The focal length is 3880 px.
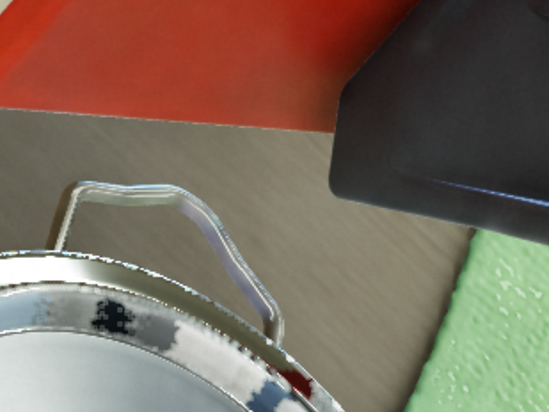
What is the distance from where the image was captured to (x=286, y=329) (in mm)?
519

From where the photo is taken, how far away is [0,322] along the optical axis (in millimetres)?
437

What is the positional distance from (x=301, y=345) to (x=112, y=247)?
3.2 centimetres

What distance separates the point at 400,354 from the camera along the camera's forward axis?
1.746 ft

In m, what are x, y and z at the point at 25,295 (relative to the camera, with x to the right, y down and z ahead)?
(-0.028, 0.010, 0.439)

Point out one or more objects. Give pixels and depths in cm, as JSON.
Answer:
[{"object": "silver pot", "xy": [203, 219], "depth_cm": 47.9}]

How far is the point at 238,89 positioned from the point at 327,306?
0.385 ft

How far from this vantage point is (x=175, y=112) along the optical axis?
41.1 cm

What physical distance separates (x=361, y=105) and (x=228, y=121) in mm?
15

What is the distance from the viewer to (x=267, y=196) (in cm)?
52.8

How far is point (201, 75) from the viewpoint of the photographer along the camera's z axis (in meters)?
0.407

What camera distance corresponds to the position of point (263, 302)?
18.87 inches

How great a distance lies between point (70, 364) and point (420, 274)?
110mm

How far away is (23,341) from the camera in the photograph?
439mm

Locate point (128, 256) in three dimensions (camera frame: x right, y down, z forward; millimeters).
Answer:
(-19, 7, 504)
